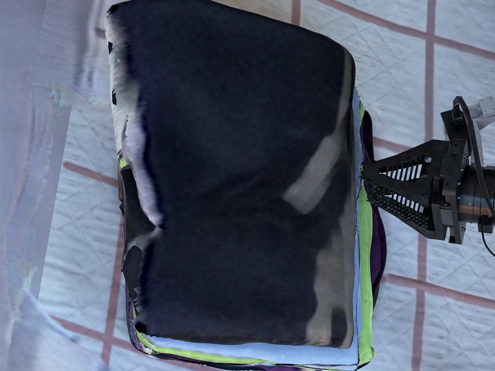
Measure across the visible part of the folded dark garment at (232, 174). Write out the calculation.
Real span ≈ 24.8 cm
Edges: (120, 175), (355, 173)
Apparent span = sqrt((355 - 120)^2 + (175 - 173)^2) = 235 px
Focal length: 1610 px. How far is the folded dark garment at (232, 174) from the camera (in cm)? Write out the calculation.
Depth = focal length * real span / apparent span = 1610 * 24.8 / 235 = 169.9 cm
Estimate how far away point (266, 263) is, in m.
1.567
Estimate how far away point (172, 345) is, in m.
1.539
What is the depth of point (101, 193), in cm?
168.3
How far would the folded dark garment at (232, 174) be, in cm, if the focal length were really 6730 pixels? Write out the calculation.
Depth = focal length * real span / apparent span = 6730 * 24.8 / 235 = 710.2 cm
